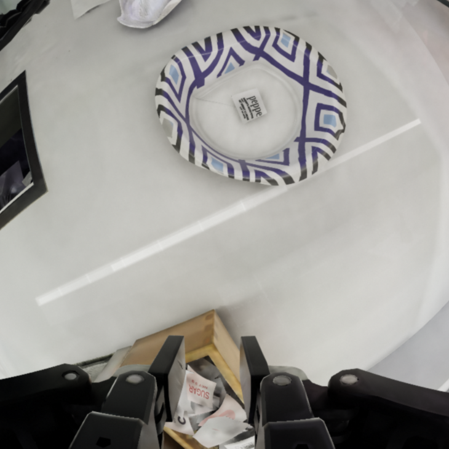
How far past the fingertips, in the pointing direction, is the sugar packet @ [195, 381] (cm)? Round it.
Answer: 6 cm
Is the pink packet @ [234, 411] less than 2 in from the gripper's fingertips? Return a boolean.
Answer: false
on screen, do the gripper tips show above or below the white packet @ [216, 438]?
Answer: above
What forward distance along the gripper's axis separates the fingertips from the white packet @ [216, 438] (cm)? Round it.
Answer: 7 cm
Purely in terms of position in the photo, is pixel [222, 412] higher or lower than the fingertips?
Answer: lower
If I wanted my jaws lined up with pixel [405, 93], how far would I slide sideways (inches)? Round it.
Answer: right 9 in
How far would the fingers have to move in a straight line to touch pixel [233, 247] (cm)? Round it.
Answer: 12 cm
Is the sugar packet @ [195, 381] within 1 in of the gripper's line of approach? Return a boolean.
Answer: false
